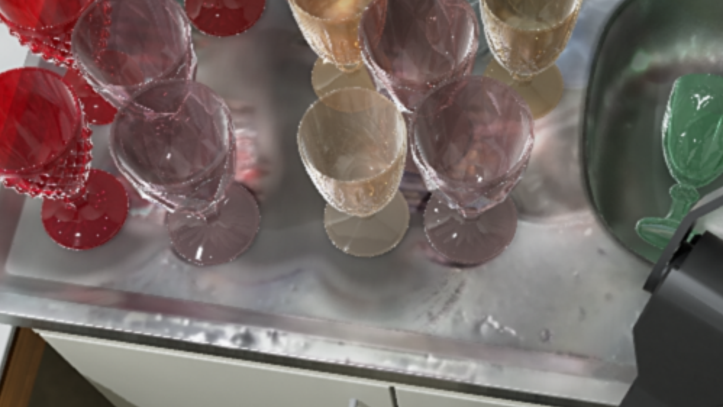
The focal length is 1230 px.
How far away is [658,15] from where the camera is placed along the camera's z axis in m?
1.14

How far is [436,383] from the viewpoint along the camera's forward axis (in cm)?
96.2

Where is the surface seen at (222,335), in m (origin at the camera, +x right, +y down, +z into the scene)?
(-0.110, 0.104, 0.978)

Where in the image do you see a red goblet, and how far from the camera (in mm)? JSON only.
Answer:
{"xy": [41, 154], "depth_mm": 982}

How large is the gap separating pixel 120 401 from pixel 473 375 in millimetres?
556

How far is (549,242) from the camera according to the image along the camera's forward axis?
1.01 m

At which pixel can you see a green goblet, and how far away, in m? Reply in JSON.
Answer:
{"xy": [703, 145], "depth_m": 1.097}

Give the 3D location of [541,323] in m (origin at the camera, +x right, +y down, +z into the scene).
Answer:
(0.144, 0.096, 0.980)

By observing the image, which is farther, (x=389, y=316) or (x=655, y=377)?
(x=389, y=316)

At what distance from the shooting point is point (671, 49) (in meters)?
1.19

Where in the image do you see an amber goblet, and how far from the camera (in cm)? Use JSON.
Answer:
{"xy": [357, 173], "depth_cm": 97.3}

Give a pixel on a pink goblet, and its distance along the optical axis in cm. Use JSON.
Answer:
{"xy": [171, 148], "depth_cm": 95.7}

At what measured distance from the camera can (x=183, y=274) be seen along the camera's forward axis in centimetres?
102.0

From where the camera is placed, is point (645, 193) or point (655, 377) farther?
point (645, 193)

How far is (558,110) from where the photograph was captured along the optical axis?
1054 mm

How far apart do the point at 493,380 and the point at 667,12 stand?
41.1cm

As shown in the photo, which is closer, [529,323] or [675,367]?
[675,367]

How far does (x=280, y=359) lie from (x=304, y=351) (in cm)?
2.5

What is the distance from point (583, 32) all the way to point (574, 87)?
5.6cm

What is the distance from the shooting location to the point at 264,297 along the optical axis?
1006 mm

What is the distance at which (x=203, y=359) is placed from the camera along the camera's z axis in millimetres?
1131
